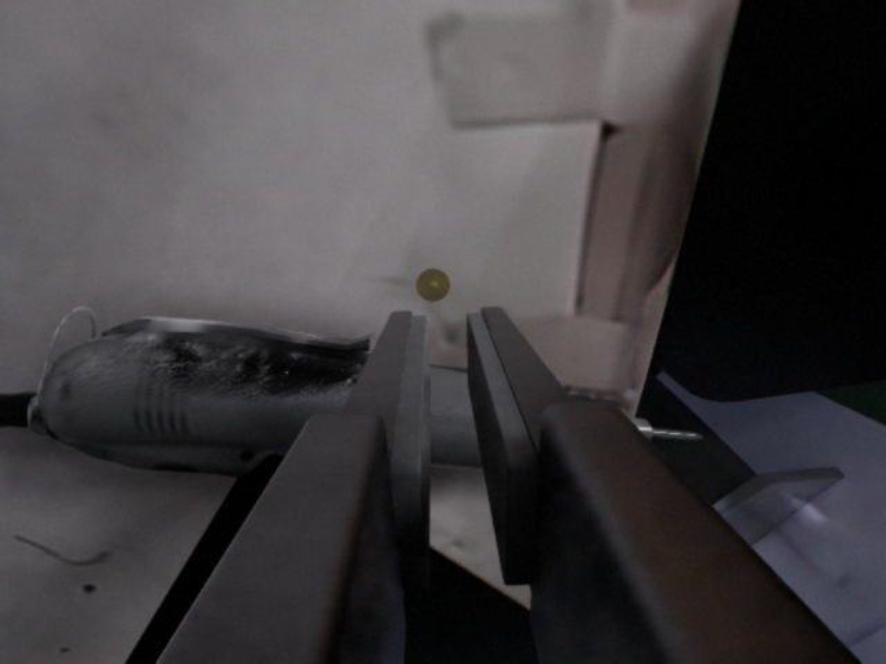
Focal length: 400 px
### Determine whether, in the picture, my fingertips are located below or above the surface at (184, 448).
above

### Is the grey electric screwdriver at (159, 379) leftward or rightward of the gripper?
left

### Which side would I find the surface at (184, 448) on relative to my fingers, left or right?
left

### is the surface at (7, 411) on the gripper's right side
no

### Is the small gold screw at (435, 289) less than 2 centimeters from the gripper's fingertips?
no

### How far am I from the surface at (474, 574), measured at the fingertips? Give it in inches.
4.7 inches

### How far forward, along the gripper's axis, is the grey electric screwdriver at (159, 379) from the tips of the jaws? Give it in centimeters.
2.8 centimeters

